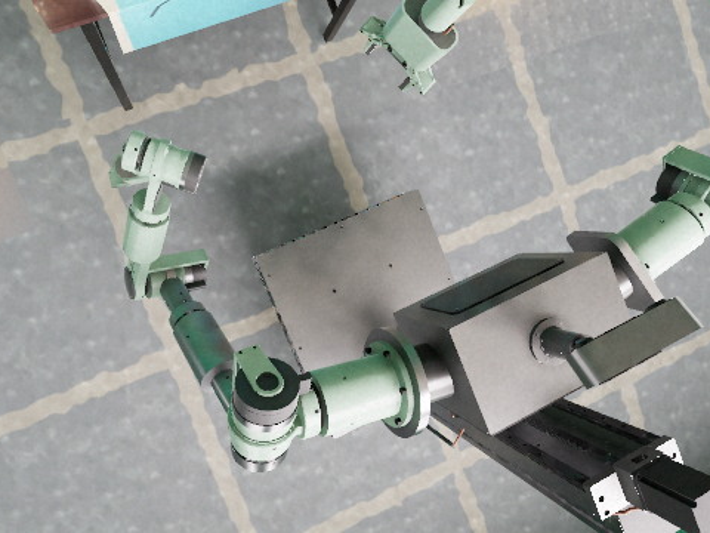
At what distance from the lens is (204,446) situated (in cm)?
181.9

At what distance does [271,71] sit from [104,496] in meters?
1.546

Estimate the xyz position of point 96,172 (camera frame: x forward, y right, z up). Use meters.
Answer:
(1.710, -0.846, 0.308)

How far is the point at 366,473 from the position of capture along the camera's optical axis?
1.982 meters

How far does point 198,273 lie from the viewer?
98.8 cm

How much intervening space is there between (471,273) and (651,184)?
2.916 ft

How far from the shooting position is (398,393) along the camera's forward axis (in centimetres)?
77.3

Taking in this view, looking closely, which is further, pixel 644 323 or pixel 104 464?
pixel 104 464

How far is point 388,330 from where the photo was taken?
31.55 inches

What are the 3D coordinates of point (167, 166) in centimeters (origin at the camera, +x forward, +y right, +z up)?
(71.3, -25.4, 13.5)

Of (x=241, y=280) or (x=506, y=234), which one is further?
(x=506, y=234)

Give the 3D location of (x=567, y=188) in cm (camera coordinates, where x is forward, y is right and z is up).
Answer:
(219.5, 84.0, 30.9)

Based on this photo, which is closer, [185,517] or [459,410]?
[459,410]

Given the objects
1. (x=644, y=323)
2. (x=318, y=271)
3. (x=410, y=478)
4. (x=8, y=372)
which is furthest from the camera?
(x=410, y=478)

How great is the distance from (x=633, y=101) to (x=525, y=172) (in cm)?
57.9

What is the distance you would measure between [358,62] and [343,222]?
0.722 m

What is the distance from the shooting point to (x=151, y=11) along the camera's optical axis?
105.0 centimetres

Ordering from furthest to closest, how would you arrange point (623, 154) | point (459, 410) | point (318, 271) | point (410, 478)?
point (623, 154), point (410, 478), point (318, 271), point (459, 410)

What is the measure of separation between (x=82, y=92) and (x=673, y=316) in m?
1.754

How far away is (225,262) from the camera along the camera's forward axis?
182.9 cm

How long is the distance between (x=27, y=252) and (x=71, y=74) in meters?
0.591

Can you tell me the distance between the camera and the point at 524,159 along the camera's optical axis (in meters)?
2.140

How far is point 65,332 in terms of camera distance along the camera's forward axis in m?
1.691
